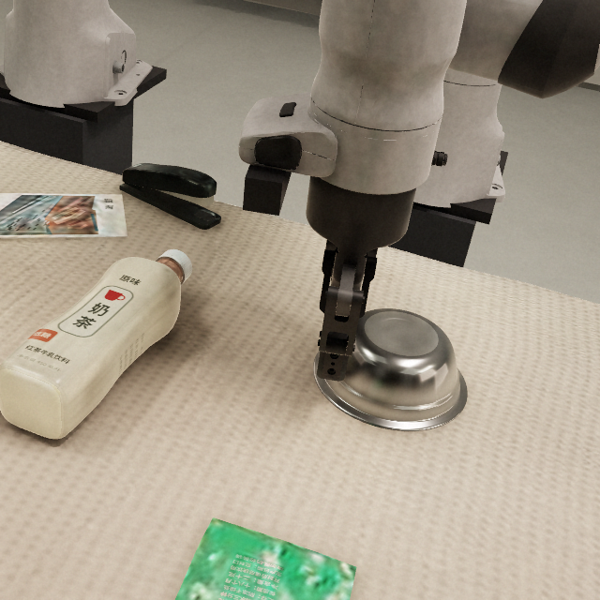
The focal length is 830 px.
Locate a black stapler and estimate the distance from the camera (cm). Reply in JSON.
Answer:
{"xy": [172, 187], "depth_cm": 85.5}

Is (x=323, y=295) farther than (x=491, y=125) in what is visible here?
No

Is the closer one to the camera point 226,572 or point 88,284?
point 226,572

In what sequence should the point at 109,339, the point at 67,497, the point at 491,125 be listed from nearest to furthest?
the point at 67,497 < the point at 109,339 < the point at 491,125

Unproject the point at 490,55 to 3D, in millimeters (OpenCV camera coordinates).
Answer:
(126, -161, 551)

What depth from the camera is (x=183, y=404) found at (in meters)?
0.63

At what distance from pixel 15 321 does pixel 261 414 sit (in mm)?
224

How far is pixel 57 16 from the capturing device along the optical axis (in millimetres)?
1004

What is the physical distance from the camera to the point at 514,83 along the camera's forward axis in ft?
1.86

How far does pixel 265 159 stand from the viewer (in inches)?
21.70

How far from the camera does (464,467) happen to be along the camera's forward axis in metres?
0.61

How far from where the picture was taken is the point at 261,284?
2.575 ft

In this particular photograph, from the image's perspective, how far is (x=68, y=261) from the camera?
77.4 cm

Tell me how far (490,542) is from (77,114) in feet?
2.47

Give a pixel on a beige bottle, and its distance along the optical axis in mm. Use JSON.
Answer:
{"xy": [32, 375], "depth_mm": 553}

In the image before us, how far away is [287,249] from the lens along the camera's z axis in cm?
84.6

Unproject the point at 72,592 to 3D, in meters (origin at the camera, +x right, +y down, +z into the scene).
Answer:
(-0.132, 0.170, 0.483)

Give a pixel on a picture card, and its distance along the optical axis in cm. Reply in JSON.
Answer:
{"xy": [44, 209], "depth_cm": 84.3}

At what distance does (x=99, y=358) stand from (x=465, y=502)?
0.28 metres

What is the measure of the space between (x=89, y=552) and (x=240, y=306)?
294mm
